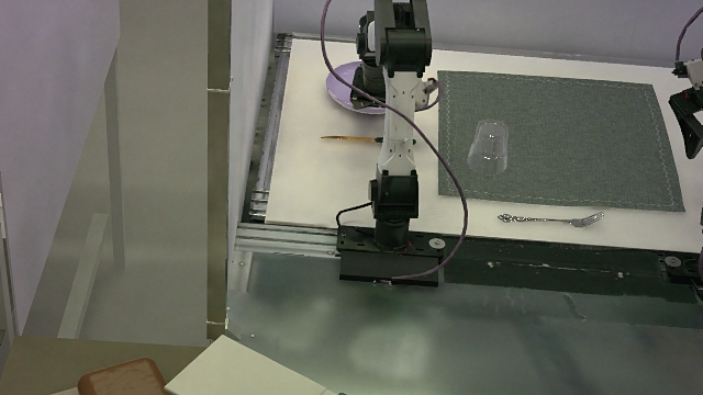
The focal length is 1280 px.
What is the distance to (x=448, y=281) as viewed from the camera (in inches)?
91.79

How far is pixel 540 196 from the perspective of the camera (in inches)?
100.89

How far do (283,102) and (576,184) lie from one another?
0.653 meters

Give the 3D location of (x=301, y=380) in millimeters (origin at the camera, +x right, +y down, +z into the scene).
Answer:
(-76, 279, 1957)

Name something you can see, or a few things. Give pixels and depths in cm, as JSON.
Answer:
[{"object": "clear glass", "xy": [490, 151], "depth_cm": 258.5}, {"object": "silver fork", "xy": [578, 224], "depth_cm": 249.8}]

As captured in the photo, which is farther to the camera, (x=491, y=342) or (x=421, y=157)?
(x=421, y=157)

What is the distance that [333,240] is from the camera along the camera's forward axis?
240.9 cm

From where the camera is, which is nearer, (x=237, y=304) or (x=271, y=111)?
(x=237, y=304)

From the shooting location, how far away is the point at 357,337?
2196mm

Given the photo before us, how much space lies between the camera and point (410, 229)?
2.451 meters

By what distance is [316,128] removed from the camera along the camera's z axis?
106.54 inches

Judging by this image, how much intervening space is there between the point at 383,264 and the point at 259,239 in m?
0.246

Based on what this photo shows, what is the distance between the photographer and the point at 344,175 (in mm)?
2580

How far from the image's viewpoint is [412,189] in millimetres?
2313

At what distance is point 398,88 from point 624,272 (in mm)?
560

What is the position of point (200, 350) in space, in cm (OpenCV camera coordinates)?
(-25.3, 25.6, 214.4)

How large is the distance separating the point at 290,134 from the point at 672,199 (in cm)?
79.4

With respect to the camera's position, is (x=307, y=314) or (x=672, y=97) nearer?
(x=307, y=314)
